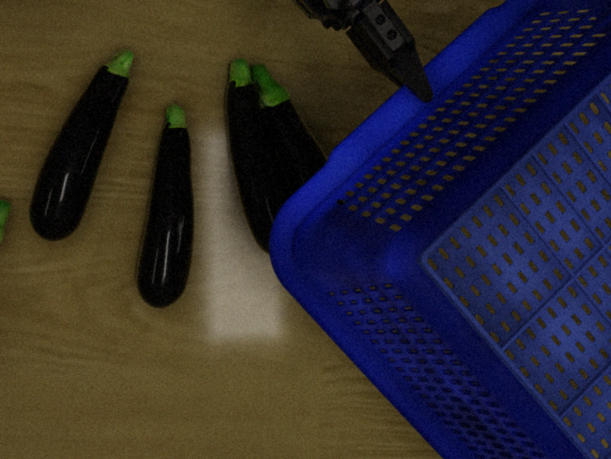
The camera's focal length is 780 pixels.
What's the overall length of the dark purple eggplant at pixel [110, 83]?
The estimated length of the dark purple eggplant at pixel [110, 83] is 0.144 m.
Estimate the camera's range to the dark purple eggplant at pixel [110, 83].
The depth at the dark purple eggplant at pixel [110, 83] is 0.604 m.
